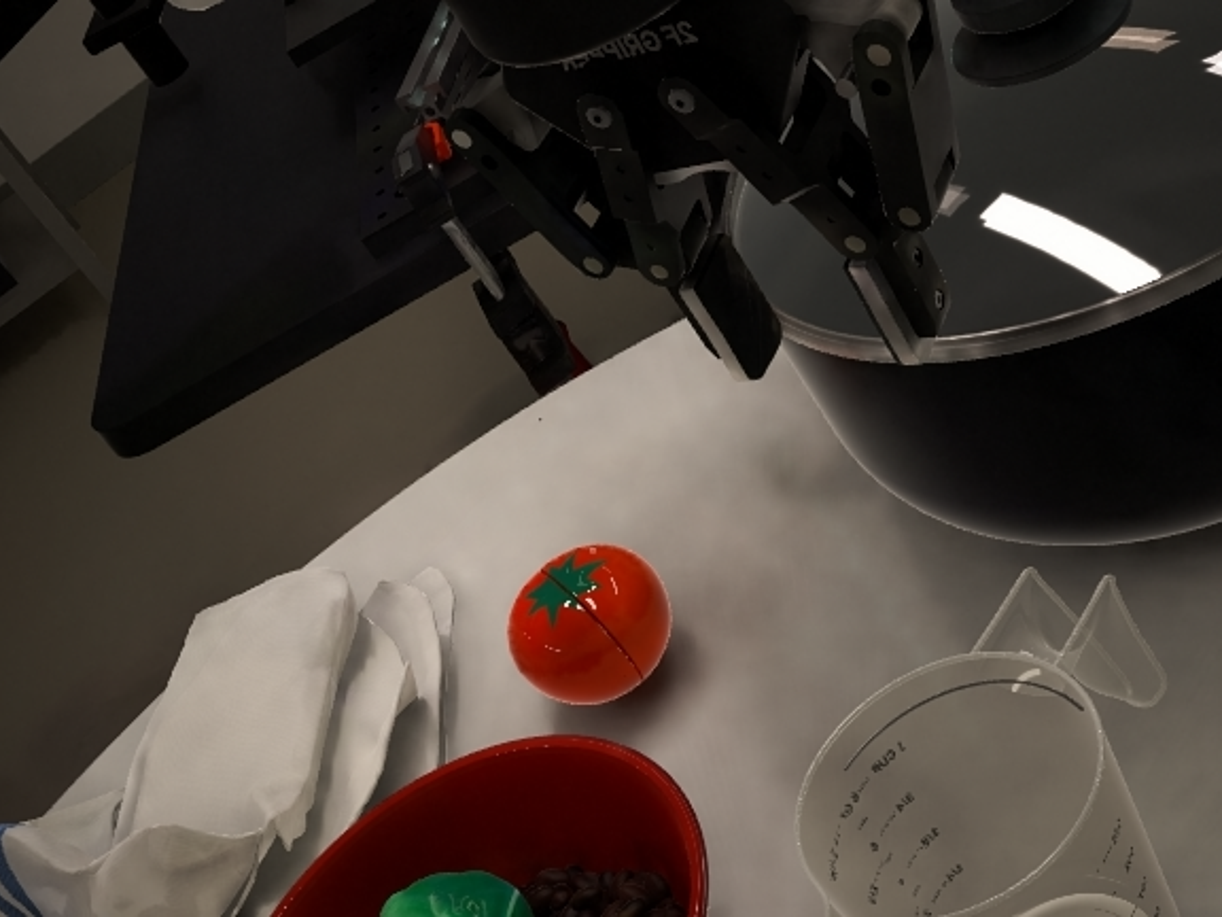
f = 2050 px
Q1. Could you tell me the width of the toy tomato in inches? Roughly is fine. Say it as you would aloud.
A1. two inches

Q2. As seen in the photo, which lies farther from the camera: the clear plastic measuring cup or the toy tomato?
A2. the toy tomato

